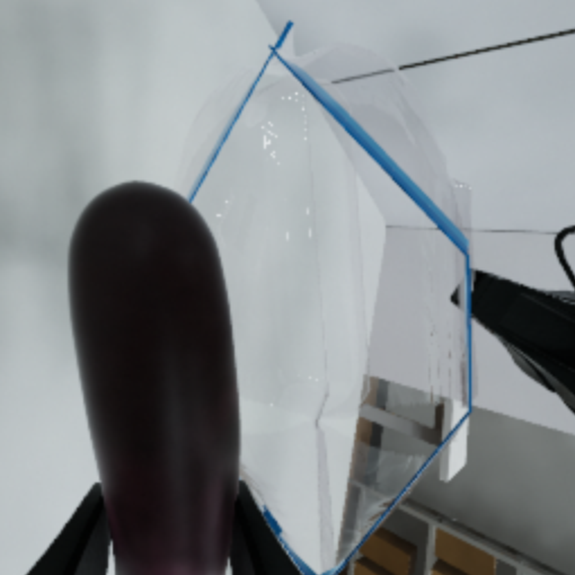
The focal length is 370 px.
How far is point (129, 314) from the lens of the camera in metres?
0.083

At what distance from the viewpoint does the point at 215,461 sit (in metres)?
0.107

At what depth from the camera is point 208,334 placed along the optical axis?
0.315ft

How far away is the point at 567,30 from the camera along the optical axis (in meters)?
0.319

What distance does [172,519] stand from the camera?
4.03 inches

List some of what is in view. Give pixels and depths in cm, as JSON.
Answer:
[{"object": "clear zip bag", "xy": [332, 186], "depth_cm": 34.2}, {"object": "purple eggplant", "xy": [172, 298], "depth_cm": 8.6}]

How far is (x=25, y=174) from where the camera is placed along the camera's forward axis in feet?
0.469

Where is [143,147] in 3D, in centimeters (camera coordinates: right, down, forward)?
(-9.7, -9.1, 20.5)

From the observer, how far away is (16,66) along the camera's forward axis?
4.95 inches

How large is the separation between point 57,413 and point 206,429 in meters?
0.141

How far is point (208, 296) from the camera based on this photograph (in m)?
0.095

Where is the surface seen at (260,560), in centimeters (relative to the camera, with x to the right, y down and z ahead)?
(-1.2, 5.9, 10.5)
